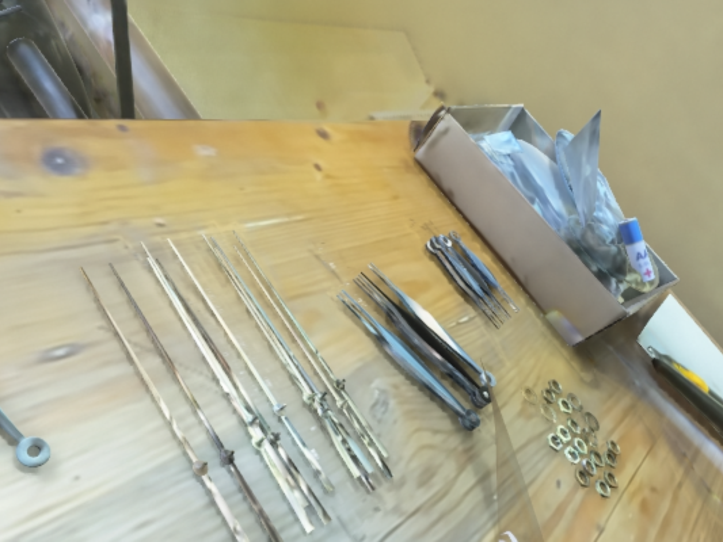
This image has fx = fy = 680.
If I drew a straight line from point <229, 461> to the cardboard parts box seen at <517, 222>, how long would it be in inches? No need to be exact. Answer: 12
If I drew a straight line from point <415, 366> to point <685, 394>, how long would it be in inches? No need to be exact. Answer: 12
If I drew a straight line from point <274, 534> to point <636, 283>, how long would it be in inches? No need to be exact. Answer: 15
If I drew a straight line from point <251, 428> to point <427, 343>, how long would it be in inches? No need to be exact. Answer: 5
If I'm looking through this camera, how far away is the cardboard parts box seen at <517, 222> in inches? No need to be exact. Answer: 19
From the camera, how far is point <685, 394> in inches? No need to be exact. Answer: 21
Estimate the extra distance from the camera to point <427, 343> compared with point <229, 461>. In inches, please. No need to be exact. Answer: 4
